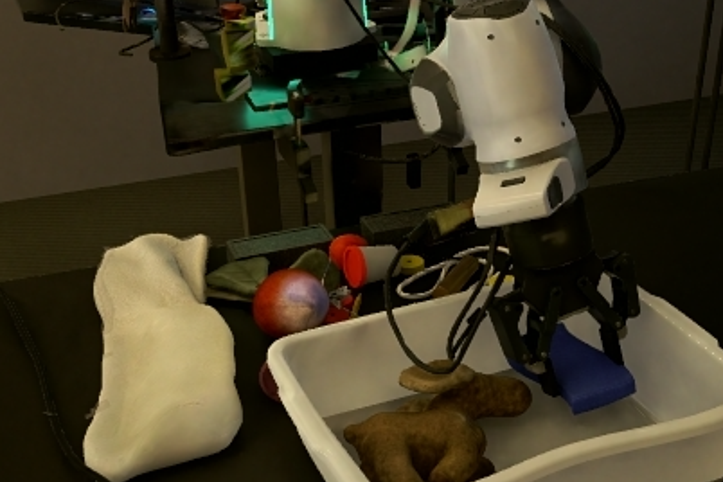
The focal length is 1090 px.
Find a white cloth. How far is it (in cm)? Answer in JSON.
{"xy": [187, 418], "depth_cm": 97.4}
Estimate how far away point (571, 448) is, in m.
0.816
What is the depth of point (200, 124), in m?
1.463
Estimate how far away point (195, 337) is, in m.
1.085
